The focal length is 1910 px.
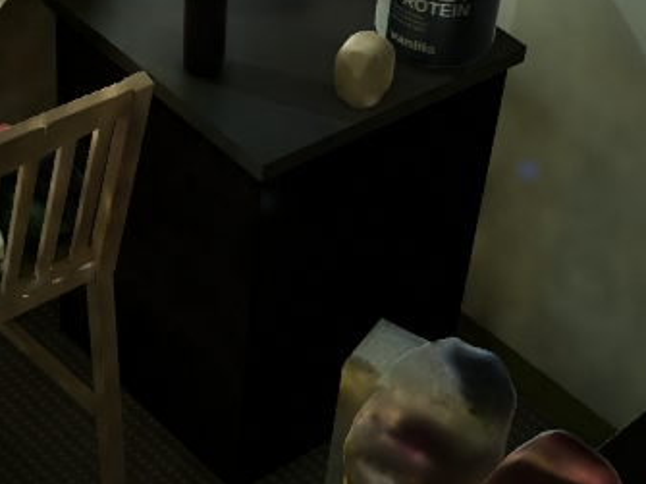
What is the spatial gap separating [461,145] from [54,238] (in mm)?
762

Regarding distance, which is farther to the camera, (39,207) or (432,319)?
(432,319)

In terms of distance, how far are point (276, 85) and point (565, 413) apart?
1.004 meters

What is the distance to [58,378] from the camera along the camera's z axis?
3423 mm

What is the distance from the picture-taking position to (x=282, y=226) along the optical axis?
309.5 centimetres

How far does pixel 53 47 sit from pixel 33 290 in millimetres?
915

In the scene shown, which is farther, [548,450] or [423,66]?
[423,66]

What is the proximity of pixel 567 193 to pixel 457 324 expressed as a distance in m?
0.515

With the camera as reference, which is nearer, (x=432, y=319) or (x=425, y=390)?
(x=425, y=390)

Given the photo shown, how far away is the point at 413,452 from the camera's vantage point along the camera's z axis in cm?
281.3

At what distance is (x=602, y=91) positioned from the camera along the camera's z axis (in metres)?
3.204

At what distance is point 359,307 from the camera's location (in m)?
3.409

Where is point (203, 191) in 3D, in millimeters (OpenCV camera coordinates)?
(-195, -82, 3128)

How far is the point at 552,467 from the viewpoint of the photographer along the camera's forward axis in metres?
2.574

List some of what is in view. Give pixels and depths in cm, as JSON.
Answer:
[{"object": "black water bottle", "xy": [213, 24], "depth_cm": 298.4}]

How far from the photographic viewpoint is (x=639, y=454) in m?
3.170

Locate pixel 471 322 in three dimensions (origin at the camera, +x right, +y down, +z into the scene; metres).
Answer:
(0.293, 0.160, 3.770)

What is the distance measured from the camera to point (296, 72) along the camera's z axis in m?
3.096
